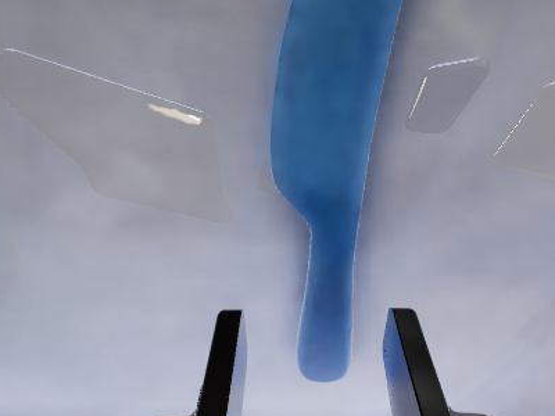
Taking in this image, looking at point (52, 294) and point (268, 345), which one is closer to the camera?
point (52, 294)

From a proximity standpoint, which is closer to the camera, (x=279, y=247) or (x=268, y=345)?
(x=279, y=247)

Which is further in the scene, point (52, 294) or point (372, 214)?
point (52, 294)

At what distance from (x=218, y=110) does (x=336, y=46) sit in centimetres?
2.9

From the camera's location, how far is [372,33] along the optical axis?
2.55 inches

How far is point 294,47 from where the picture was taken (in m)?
0.069

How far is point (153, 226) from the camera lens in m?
0.111

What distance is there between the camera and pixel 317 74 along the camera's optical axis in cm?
7.2

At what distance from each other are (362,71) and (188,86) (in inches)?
1.42

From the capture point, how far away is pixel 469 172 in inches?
3.65

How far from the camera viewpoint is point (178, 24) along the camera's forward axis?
0.070 metres

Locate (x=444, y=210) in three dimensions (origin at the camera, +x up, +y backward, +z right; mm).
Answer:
(0, -103, 47)

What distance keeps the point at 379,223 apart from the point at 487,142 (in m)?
0.036

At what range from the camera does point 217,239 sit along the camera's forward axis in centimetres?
11.4

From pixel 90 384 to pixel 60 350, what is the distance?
1.49 inches

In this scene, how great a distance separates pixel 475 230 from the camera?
0.108 meters

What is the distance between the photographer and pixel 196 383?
0.194 m

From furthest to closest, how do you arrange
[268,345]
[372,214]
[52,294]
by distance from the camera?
[268,345] → [52,294] → [372,214]

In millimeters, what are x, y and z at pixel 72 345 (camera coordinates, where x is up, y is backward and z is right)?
(-57, -167, -85)

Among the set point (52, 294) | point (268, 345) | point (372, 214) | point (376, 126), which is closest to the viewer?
point (376, 126)

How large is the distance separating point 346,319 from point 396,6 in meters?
0.097

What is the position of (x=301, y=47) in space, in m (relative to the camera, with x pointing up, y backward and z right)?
(0.030, -0.069, 0.005)

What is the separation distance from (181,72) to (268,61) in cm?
1.8
